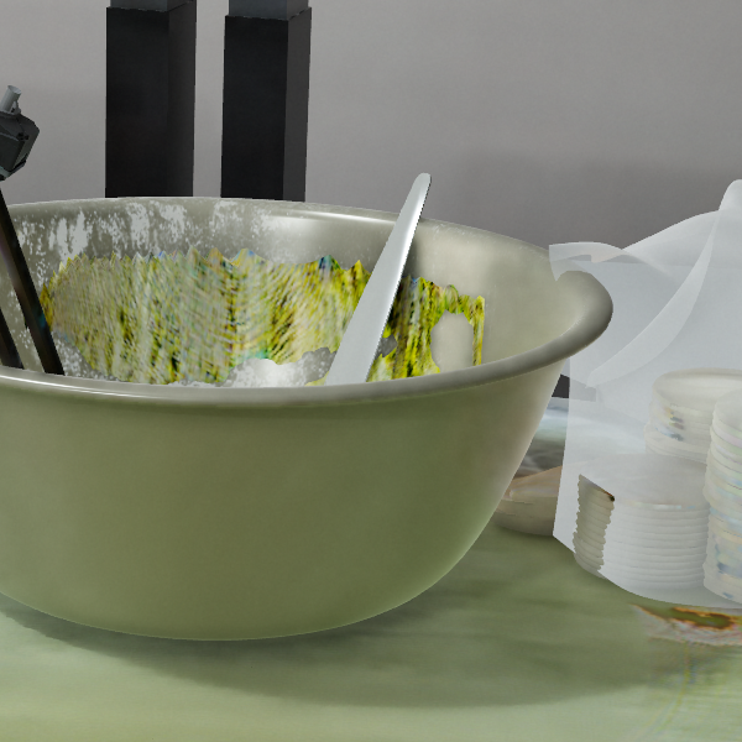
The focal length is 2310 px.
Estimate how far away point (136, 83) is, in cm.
179.1
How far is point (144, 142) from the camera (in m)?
1.80
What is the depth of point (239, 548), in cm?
83.0
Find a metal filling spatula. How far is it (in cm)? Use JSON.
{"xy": [395, 255], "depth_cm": 104.0}
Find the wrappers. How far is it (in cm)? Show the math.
Location: (595, 521)
Opposite edges: (589, 572), (596, 484)
Apparent size = sqrt((596 - 589)^2 + (572 - 484)^2) = 88 px
True size: about 3.8 cm
Distance from the camera = focal length * true size / apparent size = 2310 * 3.8 / 88 = 99.8 cm
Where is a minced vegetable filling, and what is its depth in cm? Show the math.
Location: (111, 311)
Opposite edges: (205, 257), (208, 383)
Apparent size = sqrt((208 - 205)^2 + (383 - 257)^2) = 126 px
True size: about 5.8 cm
Distance from the camera = focal length * true size / apparent size = 2310 * 5.8 / 126 = 106.3 cm
